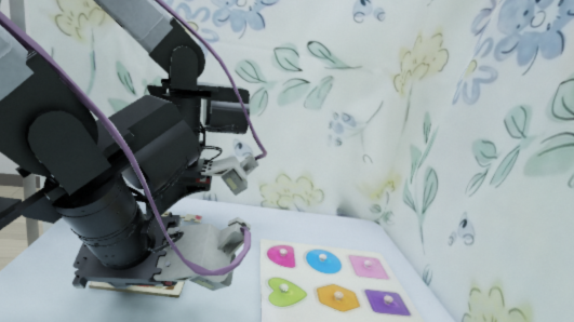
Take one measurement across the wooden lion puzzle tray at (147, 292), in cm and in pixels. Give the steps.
True span ≈ 10.1 cm
Edge pixels: (96, 289), (181, 290)
Span in the image = √((181 − 96)² + (290 − 289)²) = 85 px
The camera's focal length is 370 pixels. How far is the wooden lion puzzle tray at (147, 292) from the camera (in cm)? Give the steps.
Distance from the camera = focal length × true span ÷ span in the image = 370 × 10.1 ÷ 85 = 44.0 cm
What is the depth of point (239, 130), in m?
0.579
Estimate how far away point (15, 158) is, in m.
0.236
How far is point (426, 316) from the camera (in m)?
0.537
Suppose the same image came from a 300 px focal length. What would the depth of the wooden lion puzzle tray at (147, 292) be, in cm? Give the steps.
Distance from the camera = focal length × true span ÷ span in the image = 300 × 10.1 ÷ 85 = 35.6 cm
